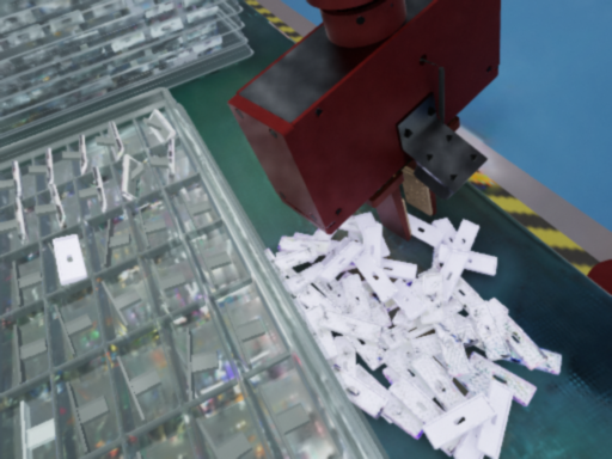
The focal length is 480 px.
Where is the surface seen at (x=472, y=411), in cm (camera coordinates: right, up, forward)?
(8.3, -9.1, 23.8)

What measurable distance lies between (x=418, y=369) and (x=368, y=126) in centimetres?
13.3

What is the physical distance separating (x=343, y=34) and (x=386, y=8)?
20mm

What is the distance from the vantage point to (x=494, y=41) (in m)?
0.26

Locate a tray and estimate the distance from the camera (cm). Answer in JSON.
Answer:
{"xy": [171, 31], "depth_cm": 51.5}

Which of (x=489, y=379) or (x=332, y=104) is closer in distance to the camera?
(x=332, y=104)

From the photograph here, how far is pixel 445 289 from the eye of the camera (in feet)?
0.95

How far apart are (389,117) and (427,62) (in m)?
0.03

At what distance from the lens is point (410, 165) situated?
308mm

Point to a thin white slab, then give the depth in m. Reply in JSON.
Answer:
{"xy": [57, 208], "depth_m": 0.264}

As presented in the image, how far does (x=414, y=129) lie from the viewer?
0.25m

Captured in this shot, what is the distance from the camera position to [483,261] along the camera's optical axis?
0.30 meters

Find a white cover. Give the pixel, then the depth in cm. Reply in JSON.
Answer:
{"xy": [434, 233], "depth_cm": 32.5}

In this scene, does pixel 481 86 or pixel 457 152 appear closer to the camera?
pixel 457 152

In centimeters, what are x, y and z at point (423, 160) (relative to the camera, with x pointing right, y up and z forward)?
(6.1, 3.5, 24.6)

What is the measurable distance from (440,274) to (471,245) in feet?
0.13

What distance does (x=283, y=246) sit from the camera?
0.34 meters

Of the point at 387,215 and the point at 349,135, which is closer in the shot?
the point at 349,135

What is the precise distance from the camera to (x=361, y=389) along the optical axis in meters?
0.26

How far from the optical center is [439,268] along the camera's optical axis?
12.39 inches
